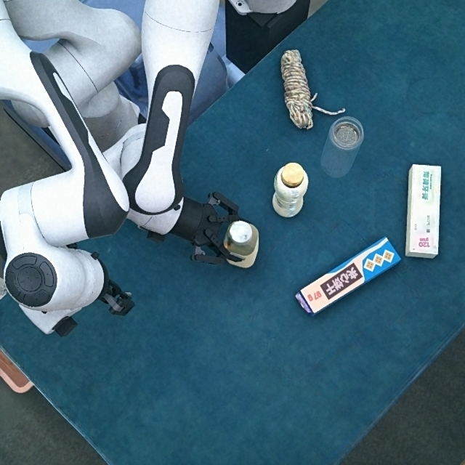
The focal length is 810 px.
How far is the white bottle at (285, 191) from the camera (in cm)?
156.2
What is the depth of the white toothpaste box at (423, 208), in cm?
168.2
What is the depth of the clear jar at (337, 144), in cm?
159.6
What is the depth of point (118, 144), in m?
1.37
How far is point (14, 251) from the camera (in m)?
1.04
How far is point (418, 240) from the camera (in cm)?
164.0
